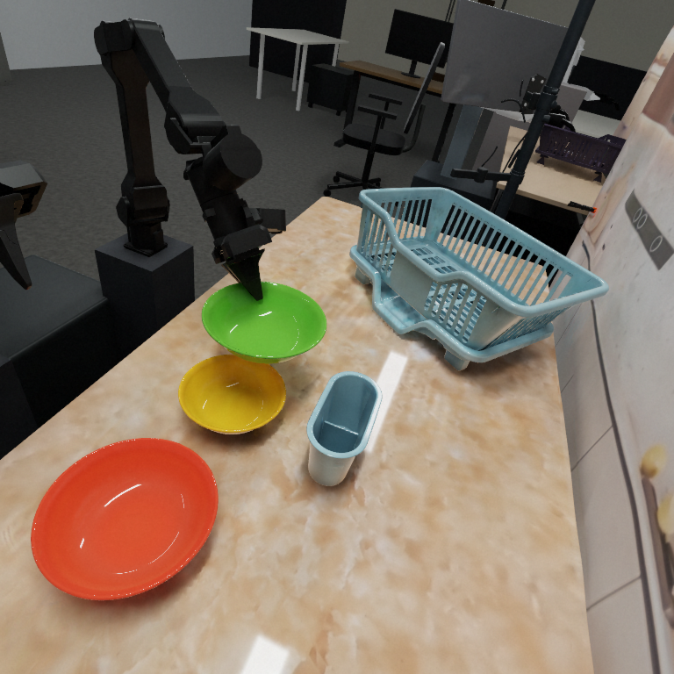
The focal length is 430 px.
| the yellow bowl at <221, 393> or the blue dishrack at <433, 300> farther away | blue dishrack |
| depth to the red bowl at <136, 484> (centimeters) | 50 |
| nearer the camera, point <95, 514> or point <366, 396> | point <95, 514> |
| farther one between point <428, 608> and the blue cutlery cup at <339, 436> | blue cutlery cup at <339, 436> |
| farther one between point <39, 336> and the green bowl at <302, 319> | point <39, 336> |
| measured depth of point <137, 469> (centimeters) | 50 |
